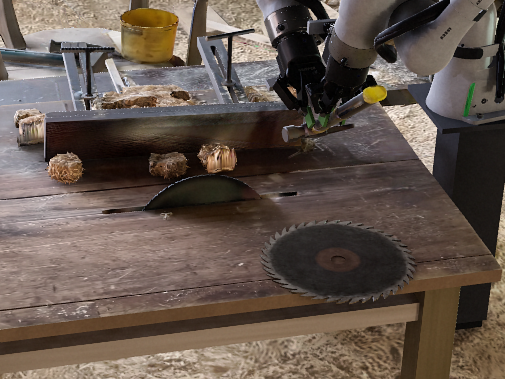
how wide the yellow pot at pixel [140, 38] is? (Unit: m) 0.14 m
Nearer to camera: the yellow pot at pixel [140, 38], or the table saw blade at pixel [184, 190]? the table saw blade
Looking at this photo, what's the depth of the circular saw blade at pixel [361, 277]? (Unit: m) 3.01 m
